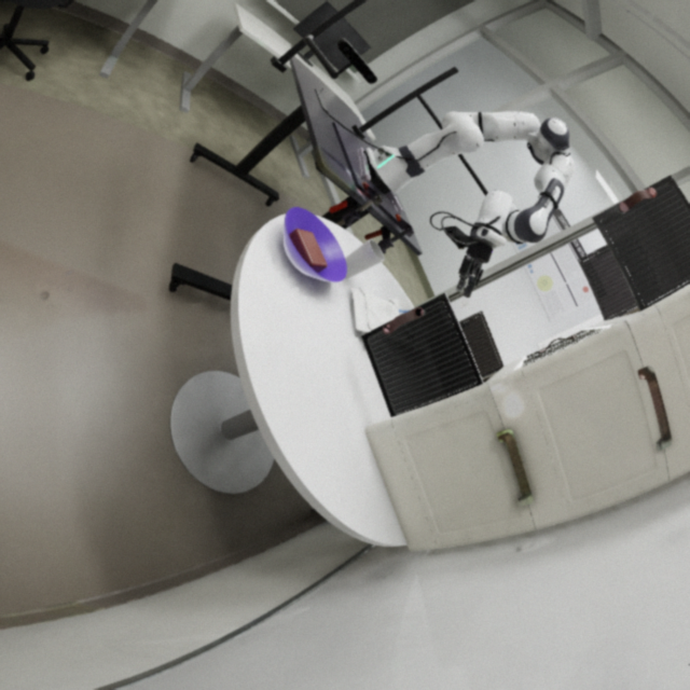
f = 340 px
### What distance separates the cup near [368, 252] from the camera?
~81.9 centimeters

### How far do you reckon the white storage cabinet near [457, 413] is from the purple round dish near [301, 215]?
~55.1 centimeters

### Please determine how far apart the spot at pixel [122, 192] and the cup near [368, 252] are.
~123.7 centimeters

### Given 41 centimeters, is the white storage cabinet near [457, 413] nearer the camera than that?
No

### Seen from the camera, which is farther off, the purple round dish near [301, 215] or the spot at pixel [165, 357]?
The spot at pixel [165, 357]

